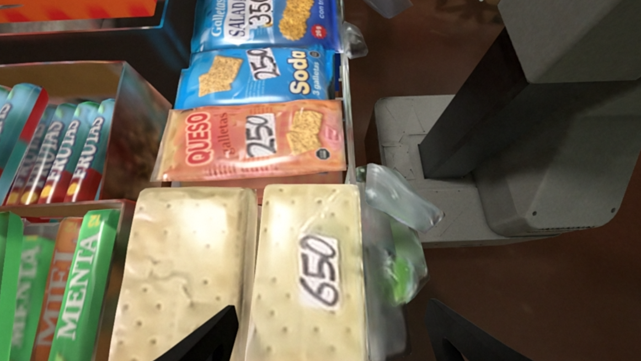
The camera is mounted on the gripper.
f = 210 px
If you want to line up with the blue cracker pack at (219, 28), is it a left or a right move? left
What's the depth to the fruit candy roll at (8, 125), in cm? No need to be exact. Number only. 14
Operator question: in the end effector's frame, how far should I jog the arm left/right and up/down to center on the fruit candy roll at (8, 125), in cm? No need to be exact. 22 left and 8 up
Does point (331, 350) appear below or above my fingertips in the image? below
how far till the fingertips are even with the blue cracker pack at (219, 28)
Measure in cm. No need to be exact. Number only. 14
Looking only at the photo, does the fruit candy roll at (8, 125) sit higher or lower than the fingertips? higher
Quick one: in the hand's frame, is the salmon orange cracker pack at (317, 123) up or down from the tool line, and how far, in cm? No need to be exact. 8 up
